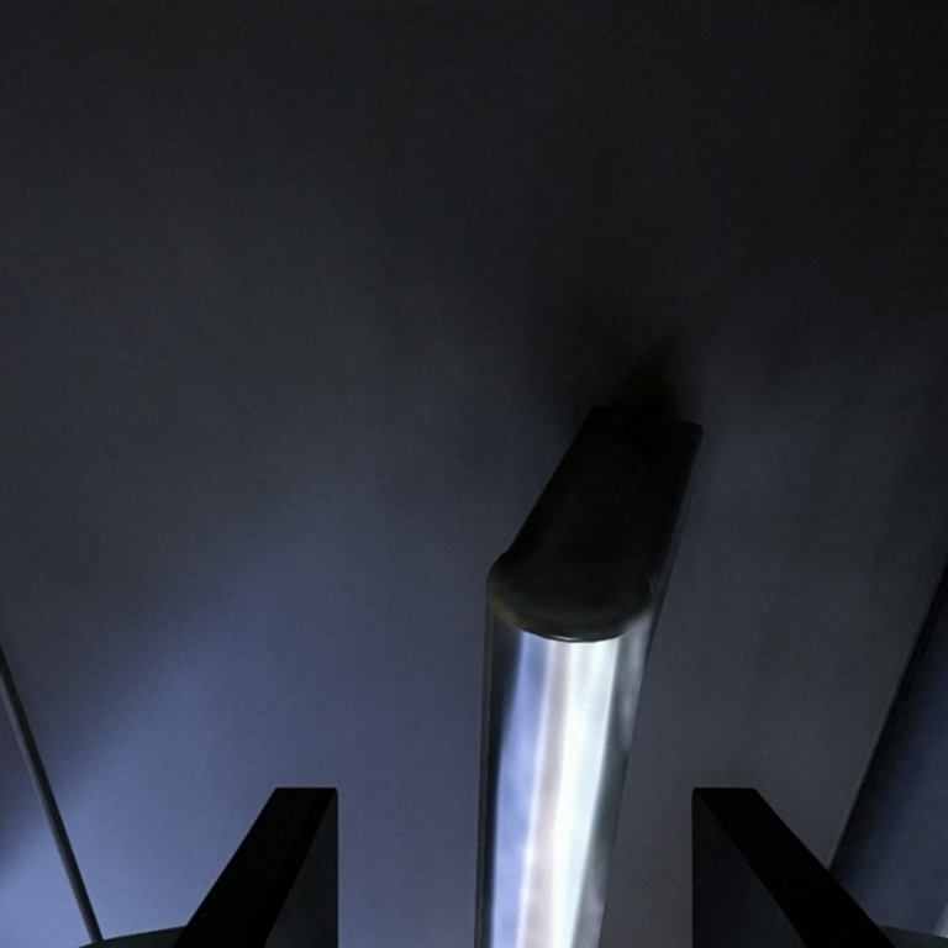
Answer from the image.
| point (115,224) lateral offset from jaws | left 5cm |
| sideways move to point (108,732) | left 8cm |
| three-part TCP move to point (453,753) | left 1cm, then up 0cm, then forward 3cm |
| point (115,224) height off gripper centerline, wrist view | up 8cm |
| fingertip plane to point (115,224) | 1cm |
